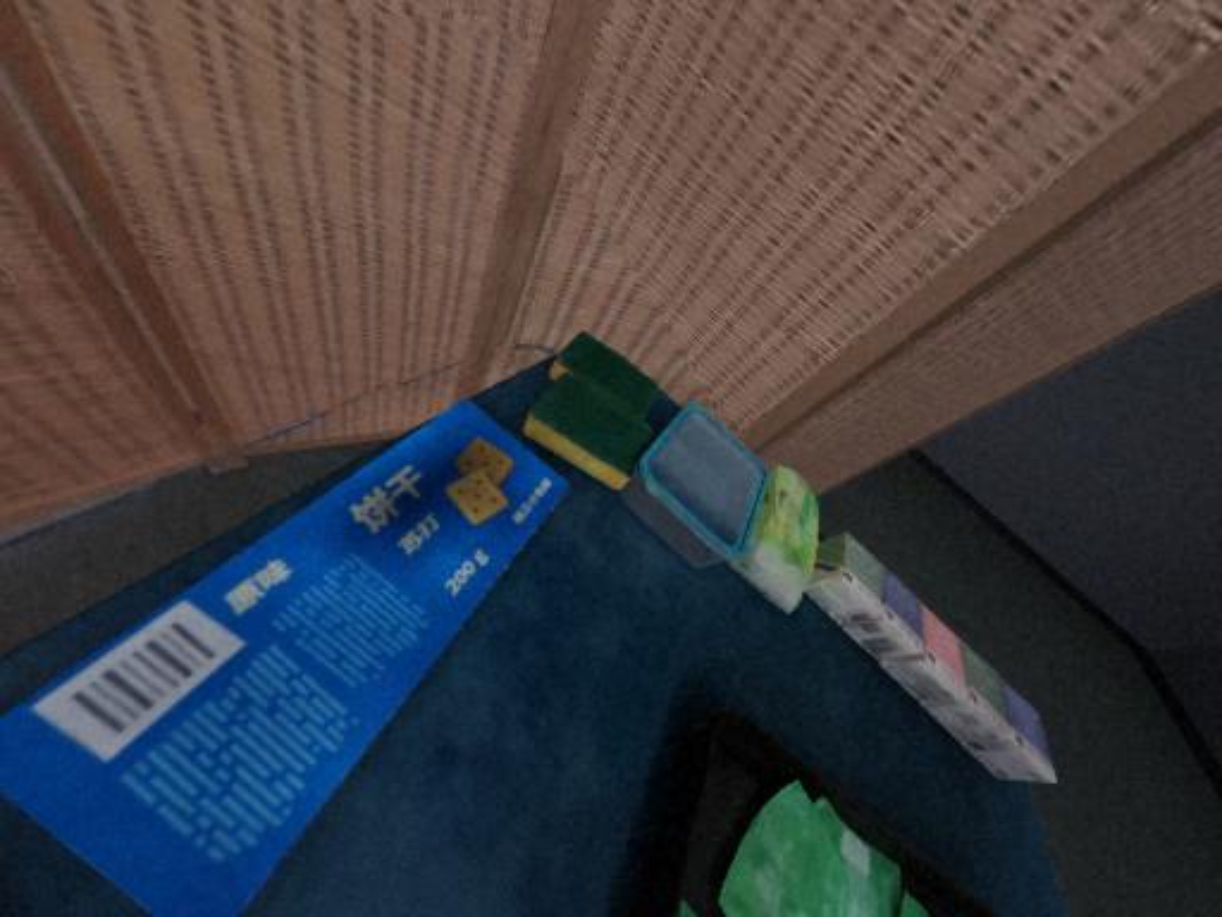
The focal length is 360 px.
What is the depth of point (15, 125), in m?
0.330
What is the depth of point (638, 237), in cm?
54.4
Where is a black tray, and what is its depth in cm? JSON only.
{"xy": [714, 829], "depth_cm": 22.3}
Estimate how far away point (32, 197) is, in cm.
36.5
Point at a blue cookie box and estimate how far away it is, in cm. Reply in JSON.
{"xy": [194, 755], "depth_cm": 12.1}
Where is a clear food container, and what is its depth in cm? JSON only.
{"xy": [650, 512], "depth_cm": 31.2}
